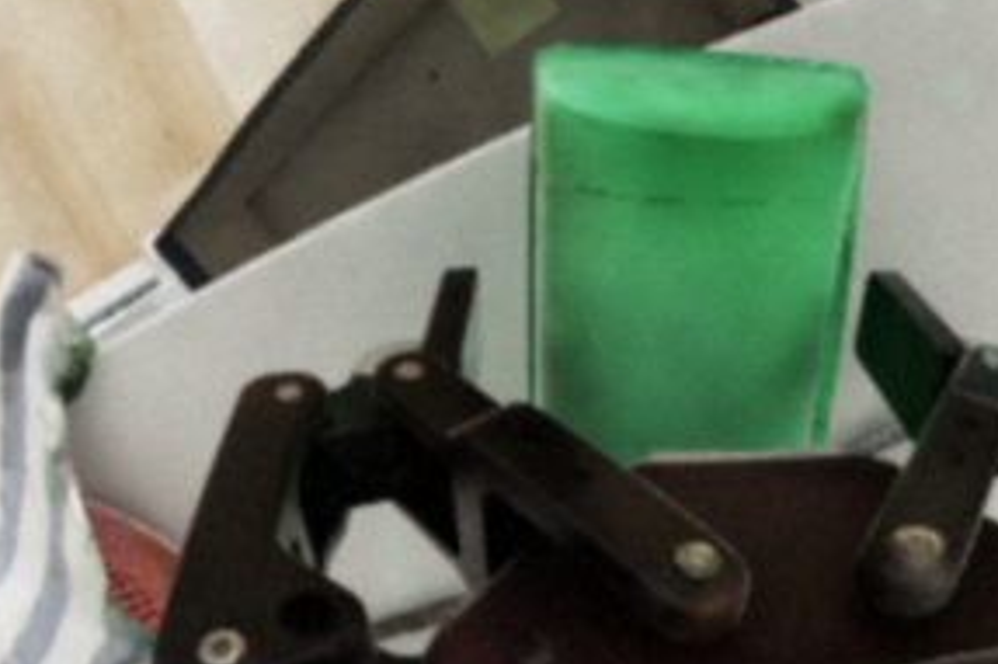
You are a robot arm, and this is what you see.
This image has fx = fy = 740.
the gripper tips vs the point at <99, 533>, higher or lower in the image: Higher.
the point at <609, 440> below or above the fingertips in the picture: Below.
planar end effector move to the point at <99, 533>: 0.238m left, 0.150m down.
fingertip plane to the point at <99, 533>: 0.050m.
